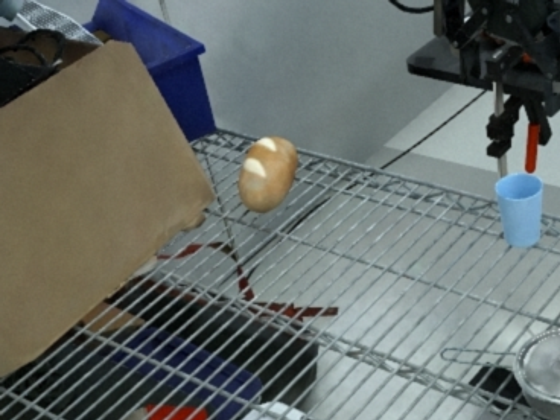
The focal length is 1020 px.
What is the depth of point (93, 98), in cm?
112.3
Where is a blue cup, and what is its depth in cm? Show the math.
Pixel: (521, 215)
Edge pixels: (518, 173), (518, 248)
Apparent size = 248 - 173 = 75 px
Actual size ≈ 7.9 cm
Depth = focal length × actual size / apparent size = 1020 × 7.9 / 75 = 107.4 cm
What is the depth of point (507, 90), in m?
1.300
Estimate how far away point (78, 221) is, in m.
1.097
